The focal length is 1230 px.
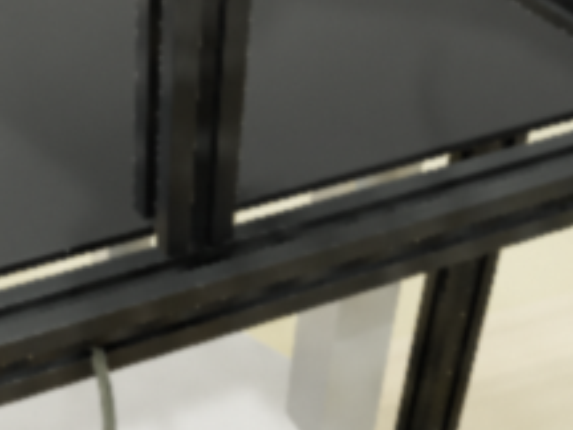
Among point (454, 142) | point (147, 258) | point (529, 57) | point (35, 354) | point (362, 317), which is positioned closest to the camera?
point (35, 354)

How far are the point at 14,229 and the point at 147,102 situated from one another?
0.073 meters

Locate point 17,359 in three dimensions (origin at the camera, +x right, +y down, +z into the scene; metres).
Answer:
(-0.096, 0.052, 0.431)

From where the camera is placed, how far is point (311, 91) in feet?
1.892

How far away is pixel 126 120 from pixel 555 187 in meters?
0.187

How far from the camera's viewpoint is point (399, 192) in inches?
20.63

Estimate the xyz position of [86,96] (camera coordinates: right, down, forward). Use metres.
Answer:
(-0.091, -0.054, 0.557)

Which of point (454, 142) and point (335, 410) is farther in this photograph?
point (335, 410)

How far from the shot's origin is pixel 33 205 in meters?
0.483

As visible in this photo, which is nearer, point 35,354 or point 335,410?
point 35,354

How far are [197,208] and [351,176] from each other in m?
0.081

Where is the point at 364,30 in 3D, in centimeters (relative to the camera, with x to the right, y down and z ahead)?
(3.9, -9.3, 63.2)

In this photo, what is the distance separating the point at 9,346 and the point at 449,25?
1.039ft

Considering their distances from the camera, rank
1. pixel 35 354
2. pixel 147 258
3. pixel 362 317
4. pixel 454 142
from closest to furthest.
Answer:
pixel 35 354
pixel 147 258
pixel 454 142
pixel 362 317

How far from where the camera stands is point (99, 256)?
1.053 metres

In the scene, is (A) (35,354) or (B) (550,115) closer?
(A) (35,354)

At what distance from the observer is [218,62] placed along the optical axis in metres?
0.438

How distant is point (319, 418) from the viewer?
731mm

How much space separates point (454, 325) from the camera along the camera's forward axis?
79.2cm

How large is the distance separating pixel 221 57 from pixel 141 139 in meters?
0.051

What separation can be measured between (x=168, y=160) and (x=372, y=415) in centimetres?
34.7

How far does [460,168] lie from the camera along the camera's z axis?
1.782 feet

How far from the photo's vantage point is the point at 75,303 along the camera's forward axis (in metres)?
0.445
